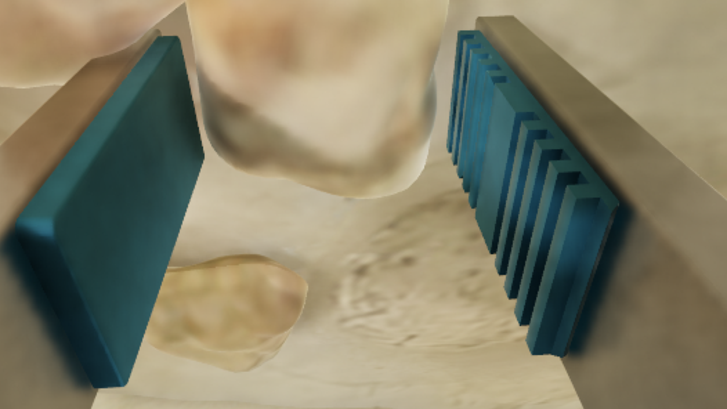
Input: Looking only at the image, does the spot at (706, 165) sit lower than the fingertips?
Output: Yes.
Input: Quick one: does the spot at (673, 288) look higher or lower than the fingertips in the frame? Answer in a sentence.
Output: In the frame, the spot at (673, 288) appears lower than the fingertips.
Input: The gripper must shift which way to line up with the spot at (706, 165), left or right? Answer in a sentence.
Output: With respect to the fingers, the spot at (706, 165) is located on the right.
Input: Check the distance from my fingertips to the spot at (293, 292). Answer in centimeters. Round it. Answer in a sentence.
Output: The separation between the fingertips and the spot at (293, 292) measures 7 cm.
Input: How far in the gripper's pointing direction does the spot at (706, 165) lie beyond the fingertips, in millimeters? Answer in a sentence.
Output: The gripper's remaining advance to be level with the spot at (706, 165) is 16 mm.
